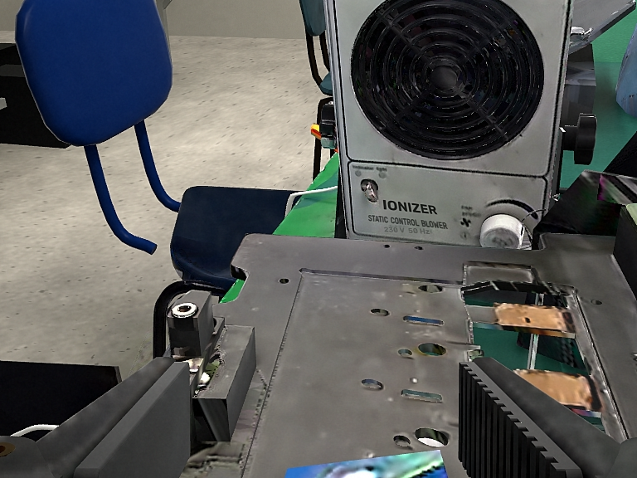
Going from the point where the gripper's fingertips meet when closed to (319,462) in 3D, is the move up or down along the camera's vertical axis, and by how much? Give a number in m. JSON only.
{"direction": "down", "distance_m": 0.029}

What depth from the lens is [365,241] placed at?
0.333 meters

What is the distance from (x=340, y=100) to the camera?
1.492 ft

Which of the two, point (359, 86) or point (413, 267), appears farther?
point (359, 86)

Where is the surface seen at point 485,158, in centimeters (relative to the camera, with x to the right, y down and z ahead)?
(10.4, -5.0, 45.1)

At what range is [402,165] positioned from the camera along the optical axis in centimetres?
47.2

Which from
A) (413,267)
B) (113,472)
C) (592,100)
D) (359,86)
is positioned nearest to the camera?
(113,472)

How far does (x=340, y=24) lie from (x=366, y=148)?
85 millimetres

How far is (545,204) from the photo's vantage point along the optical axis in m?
0.458

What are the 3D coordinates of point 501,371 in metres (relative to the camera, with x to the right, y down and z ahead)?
(0.035, 0.025, 0.137)

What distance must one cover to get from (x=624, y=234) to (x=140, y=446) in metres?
0.252

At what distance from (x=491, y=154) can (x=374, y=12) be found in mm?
113

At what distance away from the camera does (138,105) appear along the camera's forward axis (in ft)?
4.190

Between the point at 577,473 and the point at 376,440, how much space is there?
0.134 m

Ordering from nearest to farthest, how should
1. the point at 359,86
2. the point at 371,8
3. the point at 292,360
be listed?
the point at 292,360 < the point at 371,8 < the point at 359,86

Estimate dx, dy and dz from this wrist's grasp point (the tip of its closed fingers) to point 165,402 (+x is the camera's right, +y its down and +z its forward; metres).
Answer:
(-0.028, -0.007, -0.029)

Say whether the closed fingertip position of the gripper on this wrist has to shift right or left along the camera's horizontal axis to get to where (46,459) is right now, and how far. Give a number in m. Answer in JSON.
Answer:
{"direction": "left", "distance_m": 0.035}

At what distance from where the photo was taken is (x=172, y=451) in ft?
0.433

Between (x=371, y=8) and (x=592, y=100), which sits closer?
(x=371, y=8)

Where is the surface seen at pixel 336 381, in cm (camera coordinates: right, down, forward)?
(0.6, 4.8, 24.2)

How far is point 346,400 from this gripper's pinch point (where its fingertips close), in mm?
80

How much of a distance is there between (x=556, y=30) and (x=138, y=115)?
1.006m

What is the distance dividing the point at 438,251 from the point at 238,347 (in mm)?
128

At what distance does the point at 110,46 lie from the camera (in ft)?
3.958

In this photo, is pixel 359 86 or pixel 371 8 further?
pixel 359 86

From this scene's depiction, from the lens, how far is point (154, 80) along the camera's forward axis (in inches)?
52.31

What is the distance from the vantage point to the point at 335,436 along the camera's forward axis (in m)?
0.218
